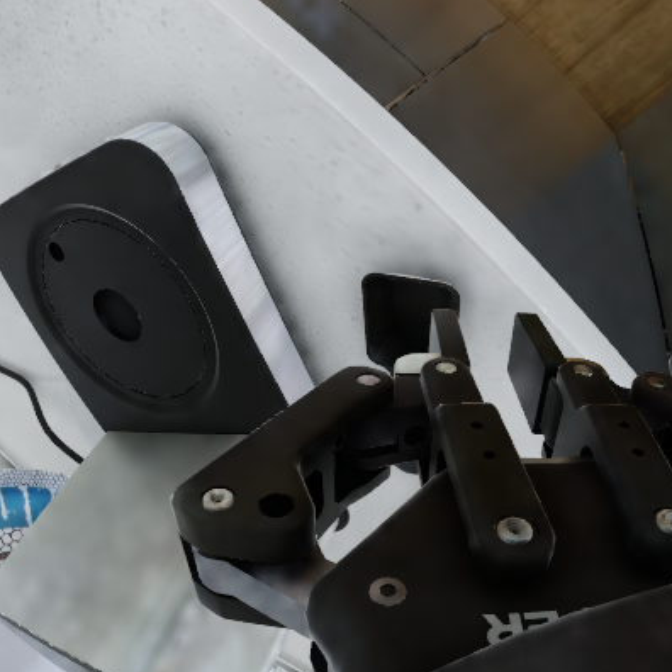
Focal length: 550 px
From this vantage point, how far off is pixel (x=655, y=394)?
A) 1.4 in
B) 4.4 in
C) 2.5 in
B
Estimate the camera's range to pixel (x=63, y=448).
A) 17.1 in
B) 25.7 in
A
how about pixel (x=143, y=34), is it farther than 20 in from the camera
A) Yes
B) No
B
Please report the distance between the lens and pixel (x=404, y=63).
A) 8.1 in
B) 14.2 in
B
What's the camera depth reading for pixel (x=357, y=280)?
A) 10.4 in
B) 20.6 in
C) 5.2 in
A
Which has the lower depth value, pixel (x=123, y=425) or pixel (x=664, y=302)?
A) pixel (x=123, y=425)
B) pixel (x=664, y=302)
A
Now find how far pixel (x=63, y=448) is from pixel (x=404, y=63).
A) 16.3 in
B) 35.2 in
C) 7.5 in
A
